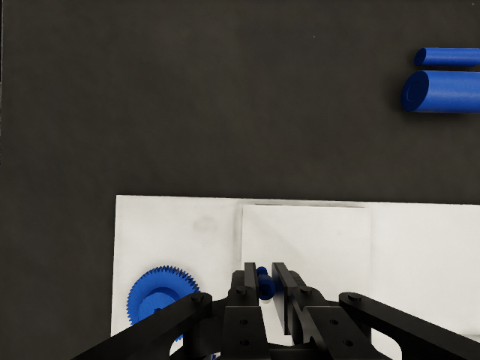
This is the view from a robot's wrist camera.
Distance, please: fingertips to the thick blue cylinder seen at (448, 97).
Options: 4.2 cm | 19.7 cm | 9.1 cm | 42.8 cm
19.7 cm
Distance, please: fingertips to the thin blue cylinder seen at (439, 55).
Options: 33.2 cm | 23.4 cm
23.4 cm
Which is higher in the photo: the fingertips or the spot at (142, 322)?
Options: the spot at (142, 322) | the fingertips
the fingertips
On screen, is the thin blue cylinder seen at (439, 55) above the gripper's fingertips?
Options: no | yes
yes
